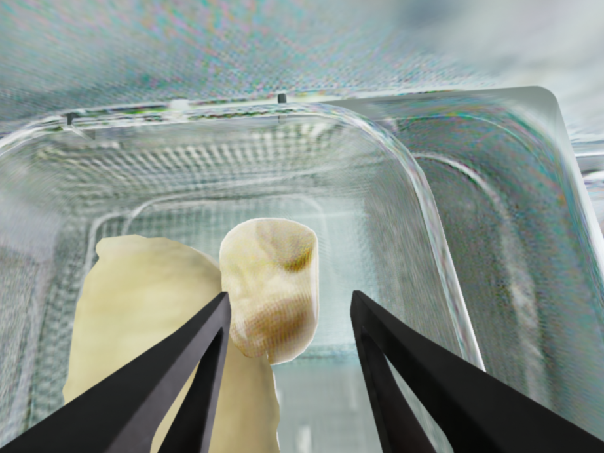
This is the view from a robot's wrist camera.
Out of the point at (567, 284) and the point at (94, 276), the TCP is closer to the point at (94, 276).
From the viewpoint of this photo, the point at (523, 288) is 0.13 m away.
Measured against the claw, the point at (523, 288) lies right.
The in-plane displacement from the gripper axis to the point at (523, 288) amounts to 0.13 m right and 0.01 m down.
